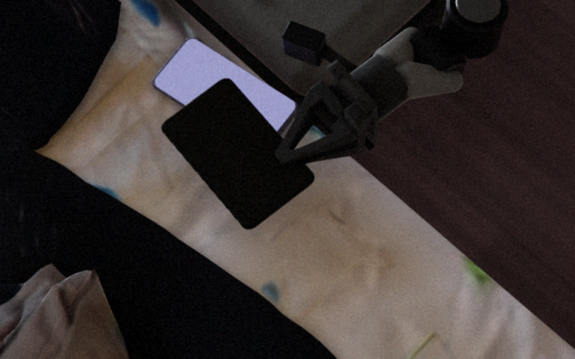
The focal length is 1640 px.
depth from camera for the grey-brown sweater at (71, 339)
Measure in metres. 1.57
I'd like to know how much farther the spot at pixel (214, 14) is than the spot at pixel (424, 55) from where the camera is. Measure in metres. 0.41
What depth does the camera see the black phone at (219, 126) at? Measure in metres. 1.65
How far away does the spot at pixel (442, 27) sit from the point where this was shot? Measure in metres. 1.71
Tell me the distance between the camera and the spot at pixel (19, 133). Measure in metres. 1.74
